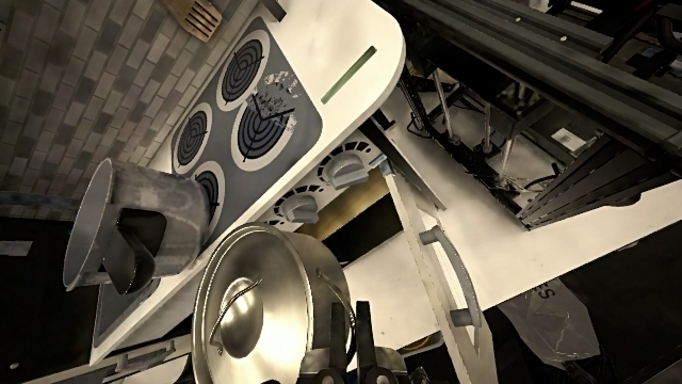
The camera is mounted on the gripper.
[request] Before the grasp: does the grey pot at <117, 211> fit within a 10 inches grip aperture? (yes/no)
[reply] yes
